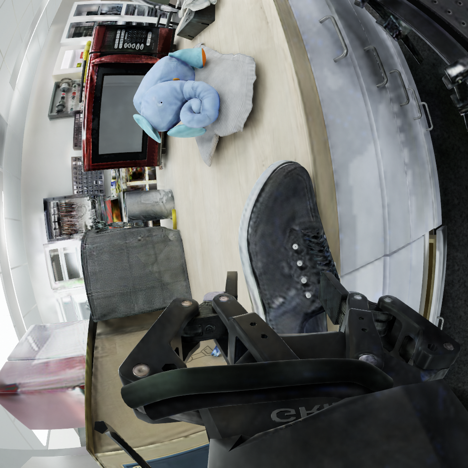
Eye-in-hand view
| gripper tip distance to the blue plush elephant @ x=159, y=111 | 31.6 cm |
| pixel x=394, y=279 L/R of the gripper | right |
| pixel x=279, y=132 lateral side relative to the gripper | right |
